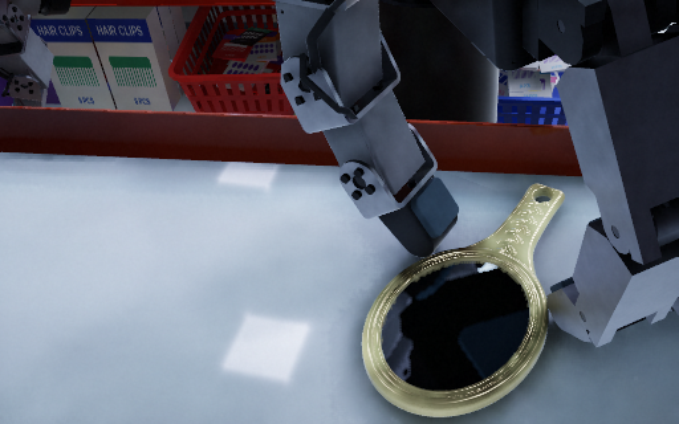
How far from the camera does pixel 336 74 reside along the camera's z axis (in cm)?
28.9

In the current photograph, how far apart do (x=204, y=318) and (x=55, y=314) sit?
2.58 inches

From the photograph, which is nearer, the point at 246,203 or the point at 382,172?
the point at 382,172

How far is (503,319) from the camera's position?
301 mm

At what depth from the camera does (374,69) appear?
311 millimetres

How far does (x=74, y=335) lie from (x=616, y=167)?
0.738ft

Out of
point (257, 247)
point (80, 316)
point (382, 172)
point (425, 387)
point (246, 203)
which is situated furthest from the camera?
point (246, 203)

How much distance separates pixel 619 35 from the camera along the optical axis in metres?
0.20

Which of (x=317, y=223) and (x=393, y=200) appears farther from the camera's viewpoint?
(x=317, y=223)

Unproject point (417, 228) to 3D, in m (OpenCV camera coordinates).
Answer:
(0.031, 0.007, 0.317)

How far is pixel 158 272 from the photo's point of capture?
0.35 metres

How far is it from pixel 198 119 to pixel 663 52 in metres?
0.25

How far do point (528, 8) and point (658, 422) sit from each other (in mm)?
149

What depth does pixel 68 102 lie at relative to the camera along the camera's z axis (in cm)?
160.5

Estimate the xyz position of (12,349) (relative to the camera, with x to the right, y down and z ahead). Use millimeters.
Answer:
(-133, 56, 322)

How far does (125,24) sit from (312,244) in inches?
47.99

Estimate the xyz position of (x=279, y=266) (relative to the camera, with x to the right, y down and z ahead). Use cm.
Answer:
(-2.6, 2.4, 34.3)

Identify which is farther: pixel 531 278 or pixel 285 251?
pixel 285 251

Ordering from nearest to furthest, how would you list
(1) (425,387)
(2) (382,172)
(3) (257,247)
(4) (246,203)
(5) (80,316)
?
(1) (425,387)
(2) (382,172)
(5) (80,316)
(3) (257,247)
(4) (246,203)

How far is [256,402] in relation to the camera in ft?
0.96

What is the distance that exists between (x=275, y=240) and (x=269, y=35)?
1.36 meters

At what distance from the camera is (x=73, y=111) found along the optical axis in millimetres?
403

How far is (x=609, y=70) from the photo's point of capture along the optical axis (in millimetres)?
196
